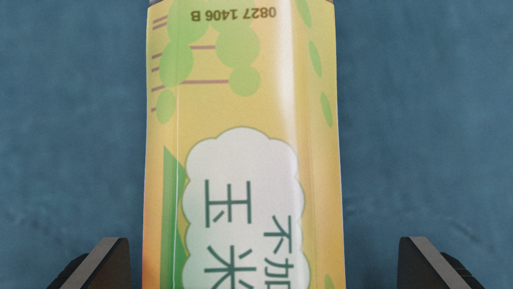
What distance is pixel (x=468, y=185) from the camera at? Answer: 7.1 inches
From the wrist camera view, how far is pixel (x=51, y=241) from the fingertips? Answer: 3.4 inches
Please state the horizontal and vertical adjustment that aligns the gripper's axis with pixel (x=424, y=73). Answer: right: 2.6 inches; up: 2.3 inches
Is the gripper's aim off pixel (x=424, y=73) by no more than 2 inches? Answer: no
